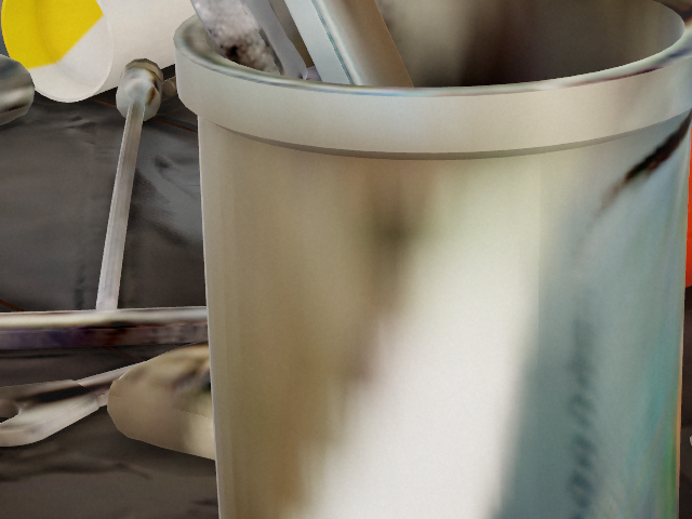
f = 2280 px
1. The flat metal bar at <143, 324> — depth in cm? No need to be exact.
67
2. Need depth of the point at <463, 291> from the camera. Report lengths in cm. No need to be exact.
43
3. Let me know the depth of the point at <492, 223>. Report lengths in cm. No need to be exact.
42
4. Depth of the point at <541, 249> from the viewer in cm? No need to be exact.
42
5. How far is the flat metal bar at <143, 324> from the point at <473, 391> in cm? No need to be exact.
25
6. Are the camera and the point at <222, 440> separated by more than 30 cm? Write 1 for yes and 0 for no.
1
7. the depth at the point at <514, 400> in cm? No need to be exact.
43
